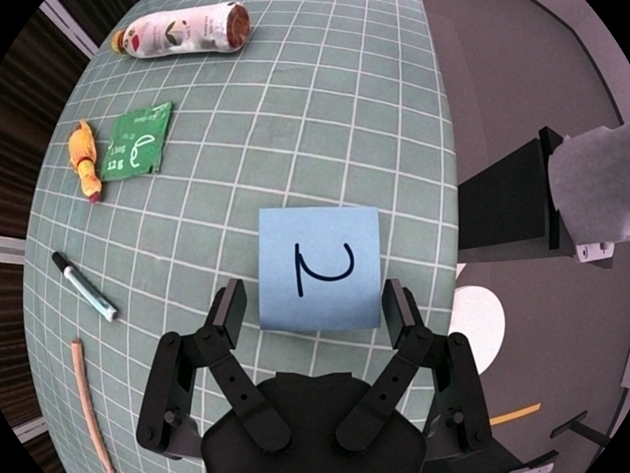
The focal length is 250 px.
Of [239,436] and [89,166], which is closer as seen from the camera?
[239,436]

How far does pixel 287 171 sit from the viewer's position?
0.693 feet

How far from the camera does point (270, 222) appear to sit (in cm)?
13.8

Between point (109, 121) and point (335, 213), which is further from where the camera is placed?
point (109, 121)

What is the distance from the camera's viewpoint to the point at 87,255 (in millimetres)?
200

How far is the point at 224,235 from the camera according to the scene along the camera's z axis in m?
0.204

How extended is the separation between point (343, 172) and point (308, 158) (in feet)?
0.110

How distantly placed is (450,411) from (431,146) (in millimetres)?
223

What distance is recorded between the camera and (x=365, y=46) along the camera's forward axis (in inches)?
9.17

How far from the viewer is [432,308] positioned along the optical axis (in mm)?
197

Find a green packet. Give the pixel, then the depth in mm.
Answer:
(128, 156), 206 mm

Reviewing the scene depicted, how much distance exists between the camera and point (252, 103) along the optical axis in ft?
0.725

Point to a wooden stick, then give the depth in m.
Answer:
(76,344), 0.176 m

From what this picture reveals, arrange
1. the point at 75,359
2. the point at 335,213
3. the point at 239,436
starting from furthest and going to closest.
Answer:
the point at 75,359, the point at 335,213, the point at 239,436

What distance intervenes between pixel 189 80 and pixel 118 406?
1.315 ft

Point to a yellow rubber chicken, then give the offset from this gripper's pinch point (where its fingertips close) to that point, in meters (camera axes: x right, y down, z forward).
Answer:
(85, 147), offset (-0.264, -0.132, 0.035)

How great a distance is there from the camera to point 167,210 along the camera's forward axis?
207mm

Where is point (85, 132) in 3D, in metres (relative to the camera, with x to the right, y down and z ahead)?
(-0.284, -0.129, 0.192)

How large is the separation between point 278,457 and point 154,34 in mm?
382

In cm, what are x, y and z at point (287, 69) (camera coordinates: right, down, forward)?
(-3.0, -18.1, 22.7)

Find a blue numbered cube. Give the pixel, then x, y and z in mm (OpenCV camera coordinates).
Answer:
(334,281), at (11, 25, 134)
